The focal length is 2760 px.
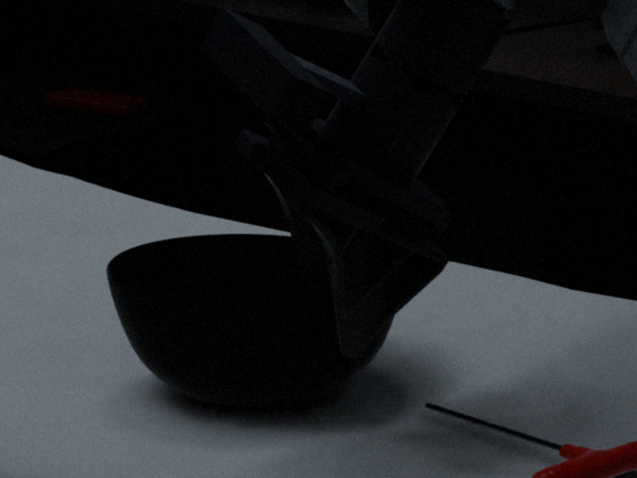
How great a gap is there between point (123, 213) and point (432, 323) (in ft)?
1.154

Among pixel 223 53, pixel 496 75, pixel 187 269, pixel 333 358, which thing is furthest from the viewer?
pixel 496 75

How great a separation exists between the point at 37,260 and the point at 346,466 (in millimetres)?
479

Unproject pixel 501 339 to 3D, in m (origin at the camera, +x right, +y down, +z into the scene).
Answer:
(0.109, 0.060, 1.647)

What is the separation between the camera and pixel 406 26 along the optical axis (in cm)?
144.4

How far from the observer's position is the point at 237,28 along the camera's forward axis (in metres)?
1.436

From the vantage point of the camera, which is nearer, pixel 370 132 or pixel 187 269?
pixel 370 132

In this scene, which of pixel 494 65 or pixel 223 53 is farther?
pixel 494 65

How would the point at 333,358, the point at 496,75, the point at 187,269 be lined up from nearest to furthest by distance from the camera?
the point at 333,358
the point at 187,269
the point at 496,75

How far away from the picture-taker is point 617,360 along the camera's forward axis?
1578 millimetres

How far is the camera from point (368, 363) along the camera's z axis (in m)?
1.646

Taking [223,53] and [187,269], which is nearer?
[223,53]

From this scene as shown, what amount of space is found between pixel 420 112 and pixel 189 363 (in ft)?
0.679

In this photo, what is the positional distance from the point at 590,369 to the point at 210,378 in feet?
0.718

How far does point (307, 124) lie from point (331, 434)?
0.691 ft

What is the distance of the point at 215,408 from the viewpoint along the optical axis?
1576 mm

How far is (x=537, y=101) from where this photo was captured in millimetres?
3304

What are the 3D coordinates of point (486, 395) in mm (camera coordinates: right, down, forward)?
(96, 89, 1577)

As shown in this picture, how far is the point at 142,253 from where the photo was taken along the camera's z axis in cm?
163.8

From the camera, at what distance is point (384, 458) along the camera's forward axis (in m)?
1.488

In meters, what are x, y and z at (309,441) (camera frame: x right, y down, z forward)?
(-0.005, 0.111, 1.517)

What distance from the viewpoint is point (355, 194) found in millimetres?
1471

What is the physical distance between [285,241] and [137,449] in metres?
0.210
